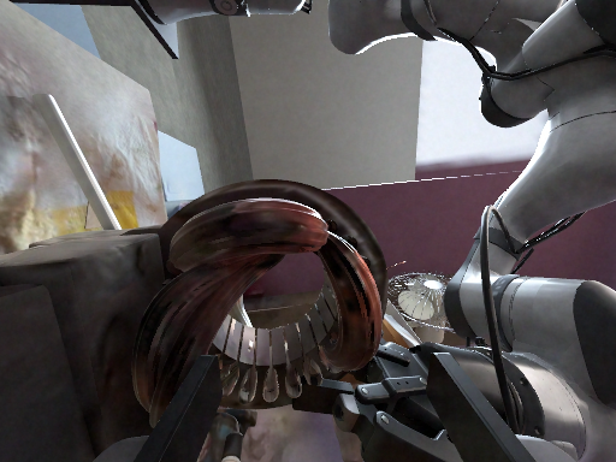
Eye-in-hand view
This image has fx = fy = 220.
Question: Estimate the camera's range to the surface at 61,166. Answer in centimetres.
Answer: roughly 21.9 cm

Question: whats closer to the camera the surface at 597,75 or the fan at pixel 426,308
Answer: the surface at 597,75

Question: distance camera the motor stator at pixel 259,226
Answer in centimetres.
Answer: roughly 9.2 cm

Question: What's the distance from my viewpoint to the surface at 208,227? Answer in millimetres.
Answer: roughly 93 mm

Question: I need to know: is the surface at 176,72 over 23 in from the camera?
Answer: yes

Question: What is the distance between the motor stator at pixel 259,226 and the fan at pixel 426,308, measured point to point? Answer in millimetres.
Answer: roughly 1085 mm

